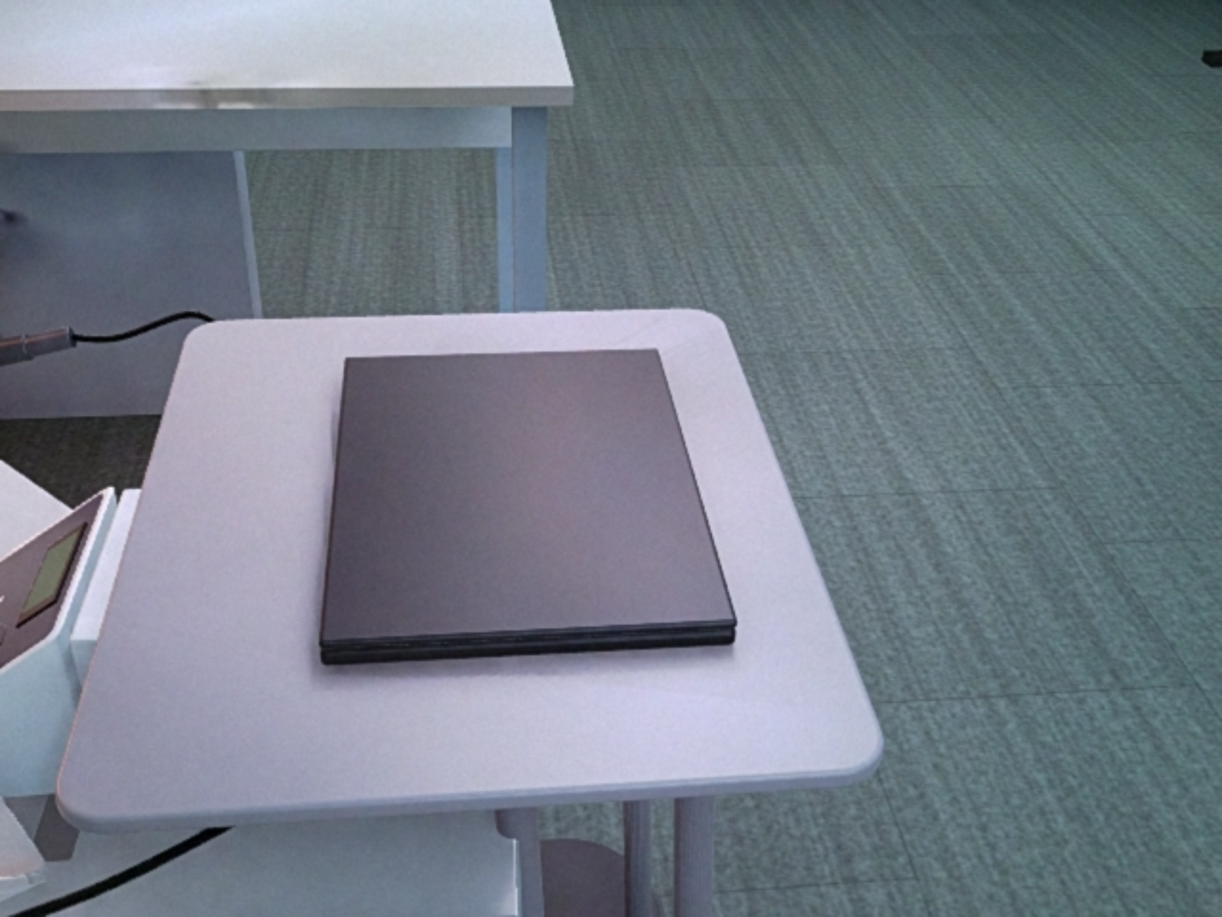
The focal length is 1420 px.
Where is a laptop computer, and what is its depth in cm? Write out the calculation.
Position in the image: (424, 547)
Opposite edges: (330, 512), (700, 493)
Span in the image = √((700 − 330)² + (512 − 493)²) = 370 px
True span ≈ 22.9 cm
Depth = focal length × true span ÷ span in the image = 1420 × 22.9 ÷ 370 = 87.9 cm
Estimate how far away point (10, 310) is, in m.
2.40
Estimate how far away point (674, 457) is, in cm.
92.5
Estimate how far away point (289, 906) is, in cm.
81.4
